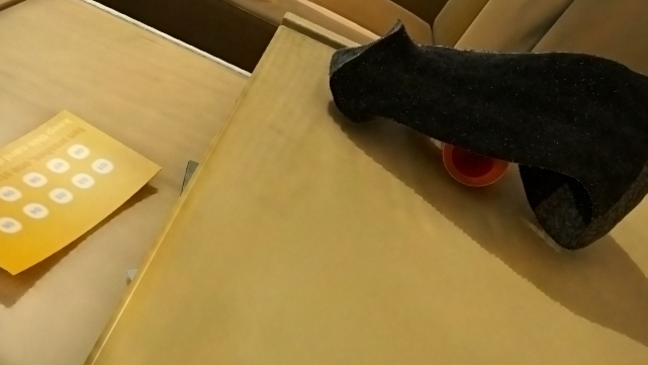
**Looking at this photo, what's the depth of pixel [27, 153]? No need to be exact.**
23 cm

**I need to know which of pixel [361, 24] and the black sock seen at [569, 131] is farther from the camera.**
pixel [361, 24]

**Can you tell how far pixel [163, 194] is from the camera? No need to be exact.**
25 cm

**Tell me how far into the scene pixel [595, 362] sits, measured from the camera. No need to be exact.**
22 cm

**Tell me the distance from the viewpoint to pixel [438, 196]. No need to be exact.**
27 cm

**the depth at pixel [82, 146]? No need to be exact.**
24 cm

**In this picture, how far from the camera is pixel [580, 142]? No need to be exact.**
25 cm

